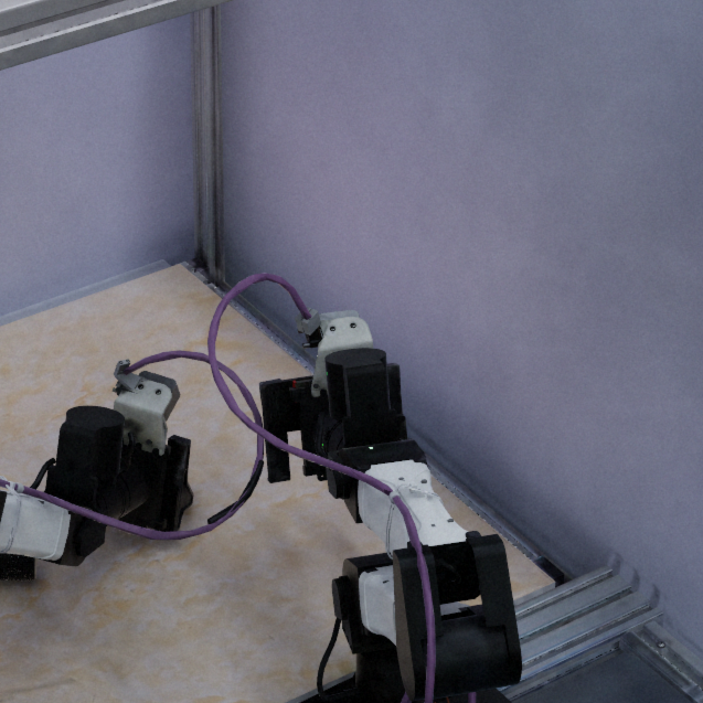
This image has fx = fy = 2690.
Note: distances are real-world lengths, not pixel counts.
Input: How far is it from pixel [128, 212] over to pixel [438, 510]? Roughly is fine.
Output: 1.0m
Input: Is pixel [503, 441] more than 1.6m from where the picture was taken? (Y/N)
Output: Y
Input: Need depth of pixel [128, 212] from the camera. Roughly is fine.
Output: 3.1m
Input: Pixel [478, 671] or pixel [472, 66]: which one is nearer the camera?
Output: Pixel [478, 671]
